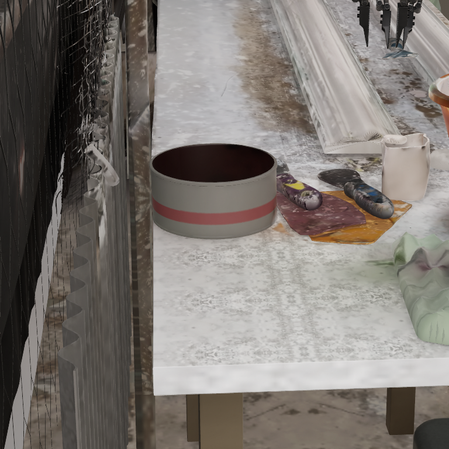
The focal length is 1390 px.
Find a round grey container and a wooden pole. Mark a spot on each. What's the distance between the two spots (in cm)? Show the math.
Round grey container: at (245, 203), depth ~ 178.7 cm
Wooden pole: at (138, 192), depth ~ 251.9 cm
Offset in the image plane ~ 18.5 cm
Depth offset = 251.9 - 178.7 = 73.2 cm
Straight-line distance = sqrt(offset in the image plane**2 + depth offset**2) = sqrt(18.5**2 + 73.2**2) = 75.5 cm
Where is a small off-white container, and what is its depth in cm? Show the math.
Location: (410, 149)
Edge pixels: (381, 167), (430, 166)
Span in pixels = sqrt((430 - 381)**2 + (167 - 166)**2) = 49 px
Real span ~ 6.8 cm
Distance from the camera = focal length * real span / span in pixels = 1390 * 6.8 / 49 = 192.9 cm
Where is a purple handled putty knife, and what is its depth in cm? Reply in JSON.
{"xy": [306, 192], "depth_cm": 189.2}
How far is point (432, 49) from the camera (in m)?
2.66
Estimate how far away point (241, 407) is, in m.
1.73
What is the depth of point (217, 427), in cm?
174.0
